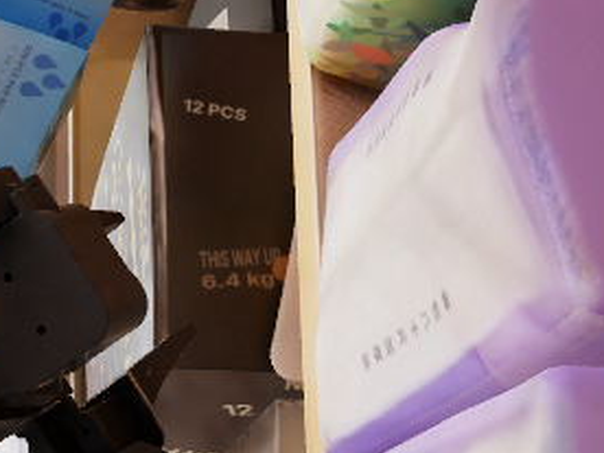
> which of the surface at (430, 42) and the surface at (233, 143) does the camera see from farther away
the surface at (233, 143)
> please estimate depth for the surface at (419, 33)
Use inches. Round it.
16 in
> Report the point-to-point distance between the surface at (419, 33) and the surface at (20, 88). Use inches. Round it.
14 in
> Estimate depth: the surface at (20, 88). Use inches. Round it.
29 in
